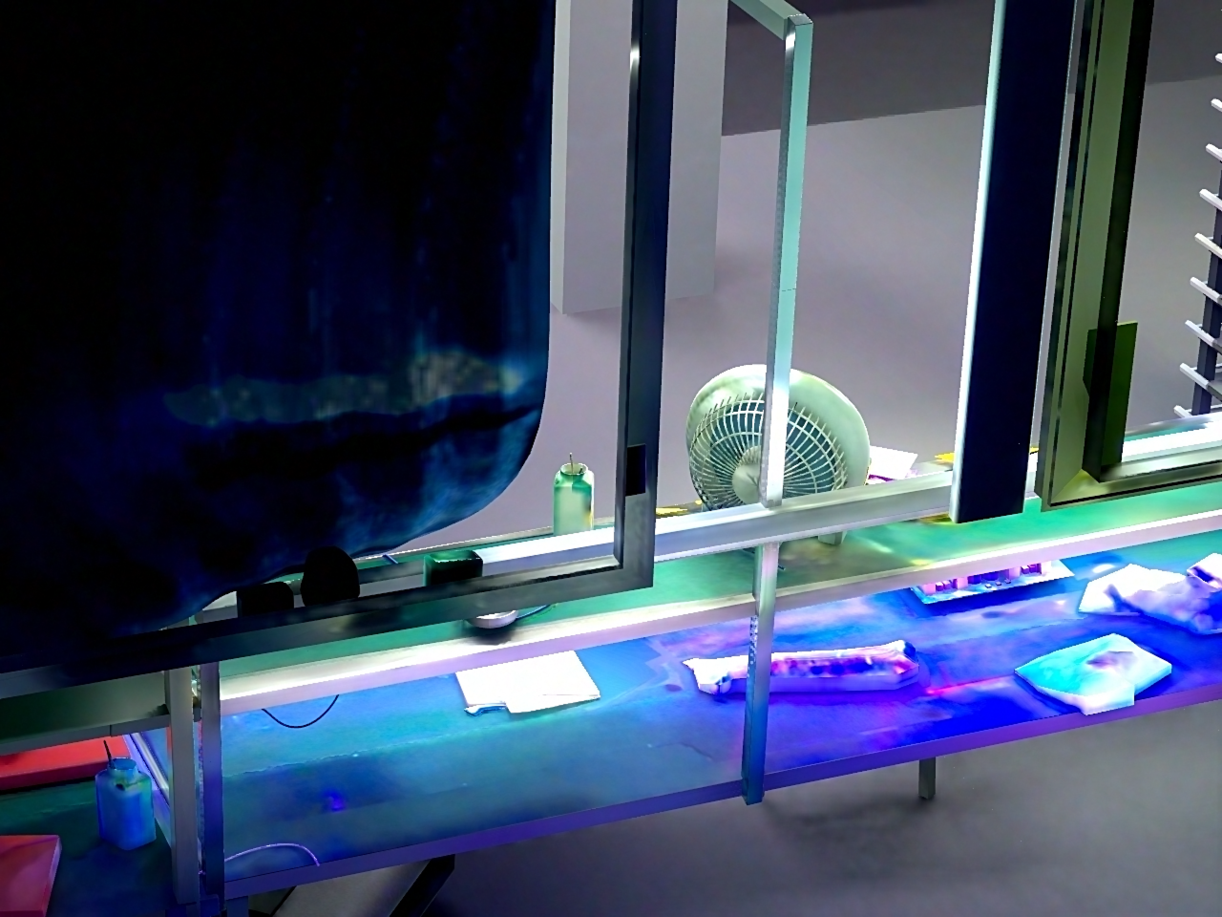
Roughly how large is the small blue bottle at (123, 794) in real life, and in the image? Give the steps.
True size ~ 12.5 cm
Endpoints: (121, 757), (128, 850)
Apparent size = sqrt((128 - 121)**2 + (850 - 757)**2) = 93 px
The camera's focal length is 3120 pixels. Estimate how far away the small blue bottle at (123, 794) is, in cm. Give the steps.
Distance from the camera = focal length * true size / apparent size = 3120 * 12.5 / 93 = 419.4 cm
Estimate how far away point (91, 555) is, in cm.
375.1
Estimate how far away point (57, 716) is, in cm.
393.6
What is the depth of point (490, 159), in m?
3.729
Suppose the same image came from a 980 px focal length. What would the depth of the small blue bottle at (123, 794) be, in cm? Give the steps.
Distance from the camera = focal length * true size / apparent size = 980 * 12.5 / 93 = 131.7 cm
